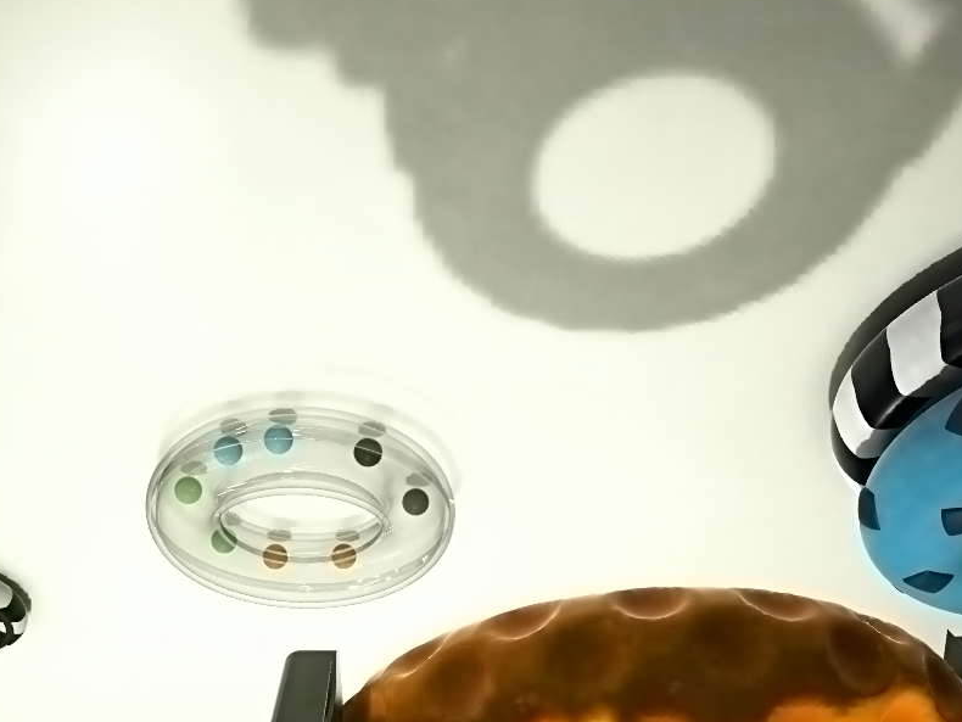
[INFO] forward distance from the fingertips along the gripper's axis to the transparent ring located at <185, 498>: 13 centimetres
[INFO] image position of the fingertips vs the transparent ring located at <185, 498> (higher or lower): lower
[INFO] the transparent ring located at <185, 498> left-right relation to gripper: left
